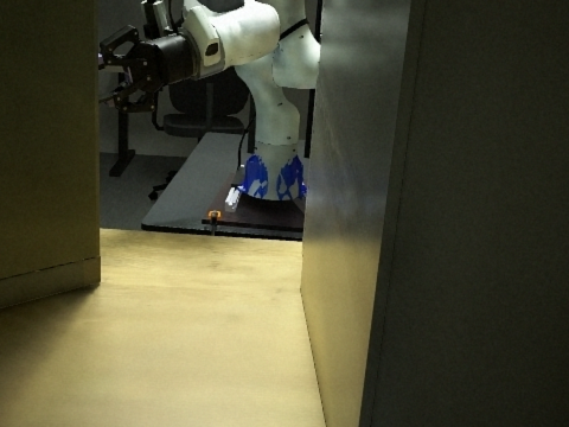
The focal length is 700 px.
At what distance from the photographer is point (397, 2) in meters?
0.462

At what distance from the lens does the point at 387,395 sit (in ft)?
1.684

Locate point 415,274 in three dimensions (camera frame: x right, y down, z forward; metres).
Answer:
(0.091, 0.042, 0.484)

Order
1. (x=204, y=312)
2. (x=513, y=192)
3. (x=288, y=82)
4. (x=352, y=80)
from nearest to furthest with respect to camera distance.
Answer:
(x=513, y=192)
(x=352, y=80)
(x=204, y=312)
(x=288, y=82)

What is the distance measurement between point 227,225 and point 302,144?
100.0cm

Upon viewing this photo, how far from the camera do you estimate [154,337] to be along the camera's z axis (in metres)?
0.820

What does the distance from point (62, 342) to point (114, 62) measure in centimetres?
46.5

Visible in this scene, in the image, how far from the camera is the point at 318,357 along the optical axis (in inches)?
29.89

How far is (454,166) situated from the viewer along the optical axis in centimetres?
46.1

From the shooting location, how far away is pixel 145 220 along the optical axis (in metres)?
1.701

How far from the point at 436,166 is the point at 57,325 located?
549mm

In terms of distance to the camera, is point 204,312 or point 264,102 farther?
point 264,102

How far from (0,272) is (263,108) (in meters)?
0.983

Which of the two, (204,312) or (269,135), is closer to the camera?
(204,312)

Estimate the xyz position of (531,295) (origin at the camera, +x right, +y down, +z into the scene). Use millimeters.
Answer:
(175, 58, 494)

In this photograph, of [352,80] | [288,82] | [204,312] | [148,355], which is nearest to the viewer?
[352,80]

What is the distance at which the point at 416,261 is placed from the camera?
1.577ft

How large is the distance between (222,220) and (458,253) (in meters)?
1.256

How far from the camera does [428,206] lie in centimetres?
46.9

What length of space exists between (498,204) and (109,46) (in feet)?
2.459

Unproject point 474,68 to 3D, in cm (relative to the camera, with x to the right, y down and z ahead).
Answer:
(12.0, -9.2, 44.1)

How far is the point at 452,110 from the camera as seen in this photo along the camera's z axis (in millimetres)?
449

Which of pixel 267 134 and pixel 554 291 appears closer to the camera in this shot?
pixel 554 291
